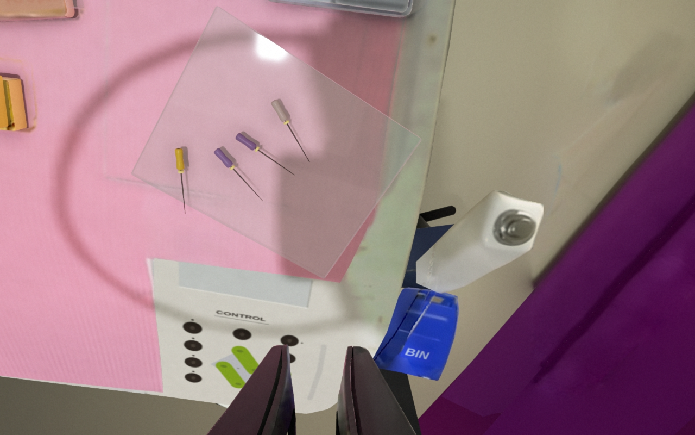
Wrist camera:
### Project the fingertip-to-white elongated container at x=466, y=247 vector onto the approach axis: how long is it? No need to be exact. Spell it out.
seventeen centimetres

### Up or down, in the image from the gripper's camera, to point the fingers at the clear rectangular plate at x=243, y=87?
up

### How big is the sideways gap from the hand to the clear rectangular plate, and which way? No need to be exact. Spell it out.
left: four centimetres

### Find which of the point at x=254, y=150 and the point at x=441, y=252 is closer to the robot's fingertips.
the point at x=254, y=150

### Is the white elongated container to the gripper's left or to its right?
right

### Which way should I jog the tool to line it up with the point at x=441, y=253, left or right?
right

